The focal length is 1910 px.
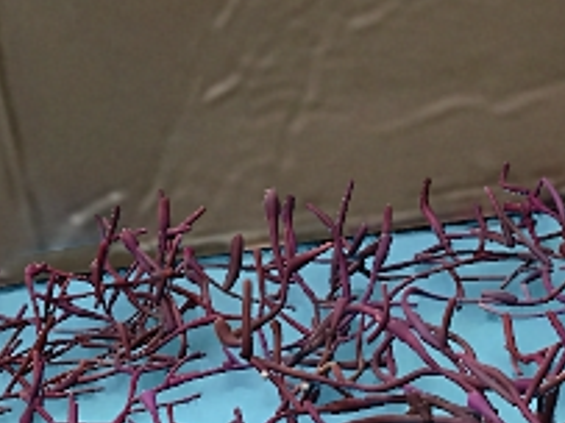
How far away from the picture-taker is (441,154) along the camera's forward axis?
73.4 centimetres

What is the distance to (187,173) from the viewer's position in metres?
0.750

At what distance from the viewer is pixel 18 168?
29.57 inches

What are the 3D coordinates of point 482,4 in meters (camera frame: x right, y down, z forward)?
(0.075, -0.077, 0.716)

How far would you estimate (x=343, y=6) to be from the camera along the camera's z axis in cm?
72.4

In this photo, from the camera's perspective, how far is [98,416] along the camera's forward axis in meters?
0.622

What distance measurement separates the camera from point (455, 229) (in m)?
0.729

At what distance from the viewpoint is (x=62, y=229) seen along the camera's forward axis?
757 millimetres

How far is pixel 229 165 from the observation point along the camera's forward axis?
2.451 feet

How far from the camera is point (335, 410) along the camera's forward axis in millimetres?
558
